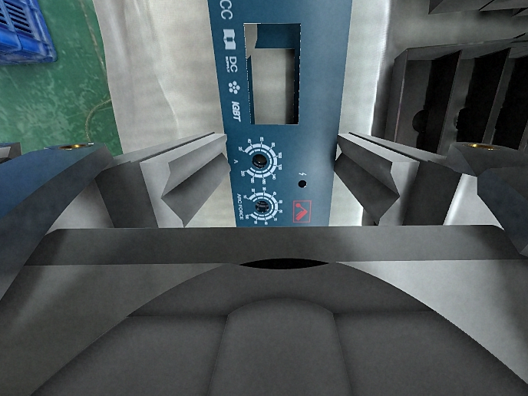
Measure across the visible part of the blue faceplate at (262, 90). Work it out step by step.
Physical size: about 6.2 cm
Edges: (218, 90), (342, 90)
Apparent size = 342 - 218 = 124 px
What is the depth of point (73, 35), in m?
0.733
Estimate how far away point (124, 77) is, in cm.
13.7
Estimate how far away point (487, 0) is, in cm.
8.2
